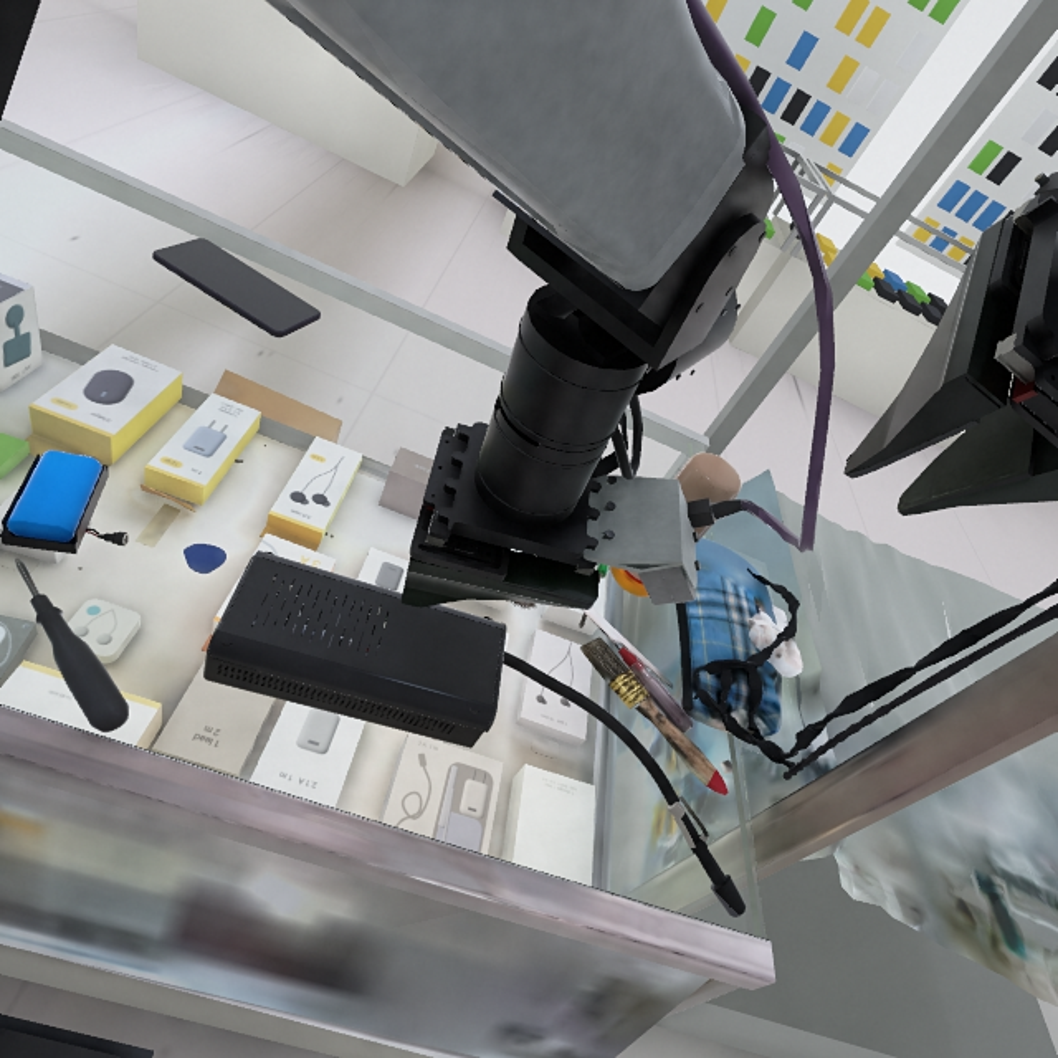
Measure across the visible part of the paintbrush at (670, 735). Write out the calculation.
True size ≈ 15.6 cm
Edges: (588, 642), (722, 795)
Apparent size = √((722 - 588)² + (795 - 642)²) = 203 px
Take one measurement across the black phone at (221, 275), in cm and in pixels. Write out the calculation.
True size ≈ 16.5 cm
Edges: (172, 244), (302, 327)
Apparent size = √((302 - 172)² + (327 - 244)²) = 154 px
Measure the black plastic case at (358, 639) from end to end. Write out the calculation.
True size ≈ 18.1 cm
Edges: (230, 601), (500, 682)
Apparent size = √((500 - 230)² + (682 - 601)²) = 282 px
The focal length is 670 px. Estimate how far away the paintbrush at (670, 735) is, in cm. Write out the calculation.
Depth = focal length · true size / apparent size = 670 · 15.6 / 203 = 51.5 cm
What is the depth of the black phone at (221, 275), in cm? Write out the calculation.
Depth = focal length · true size / apparent size = 670 · 16.5 / 154 = 71.8 cm
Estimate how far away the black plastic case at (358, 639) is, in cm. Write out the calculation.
Depth = focal length · true size / apparent size = 670 · 18.1 / 282 = 43.0 cm
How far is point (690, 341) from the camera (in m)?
0.255
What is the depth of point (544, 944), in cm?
45.1
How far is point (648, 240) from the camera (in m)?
0.184
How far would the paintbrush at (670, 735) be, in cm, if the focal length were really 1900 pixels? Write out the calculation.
Depth = focal length · true size / apparent size = 1900 · 15.6 / 203 = 146.0 cm
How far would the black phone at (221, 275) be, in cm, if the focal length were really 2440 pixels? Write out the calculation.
Depth = focal length · true size / apparent size = 2440 · 16.5 / 154 = 261.4 cm
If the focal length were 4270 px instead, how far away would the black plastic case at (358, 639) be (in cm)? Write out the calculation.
Depth = focal length · true size / apparent size = 4270 · 18.1 / 282 = 274.1 cm
